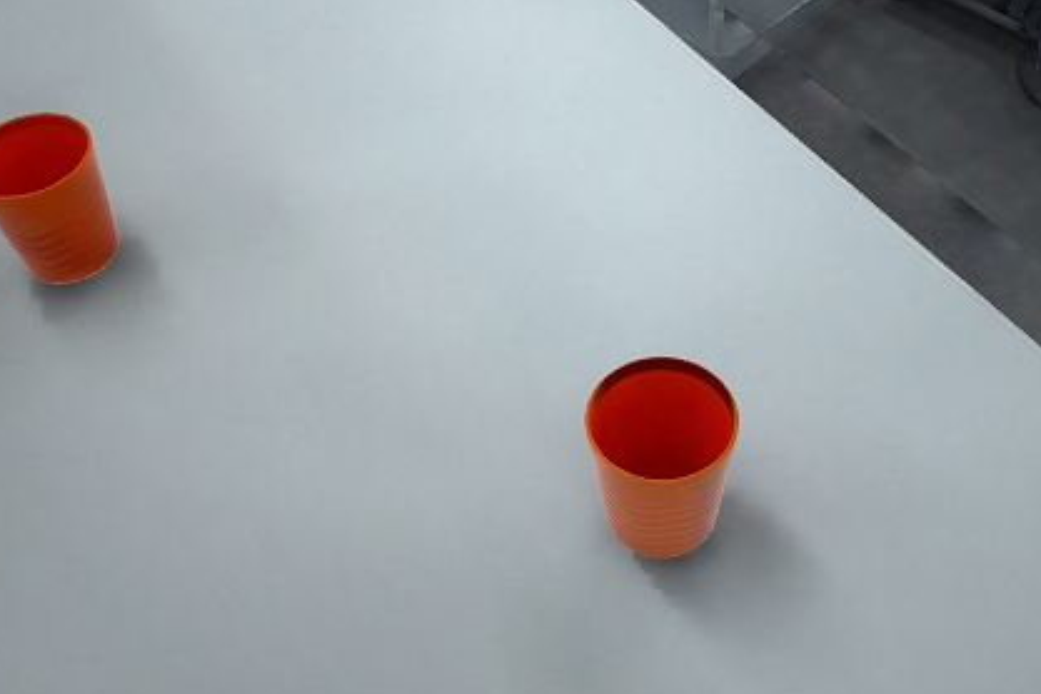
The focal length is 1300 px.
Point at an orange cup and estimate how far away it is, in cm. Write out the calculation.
Pixel: (51, 223)
Edge pixels: (16, 117), (63, 281)
Size in pixels = sqrt((63 - 16)^2 + (281 - 117)^2) = 171 px
Physical size: about 9.5 cm
Depth = focal length * physical size / size in pixels = 1300 * 9.5 / 171 = 72.2 cm
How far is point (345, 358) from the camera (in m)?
0.71
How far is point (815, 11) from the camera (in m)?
1.91
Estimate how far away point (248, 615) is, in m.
0.60
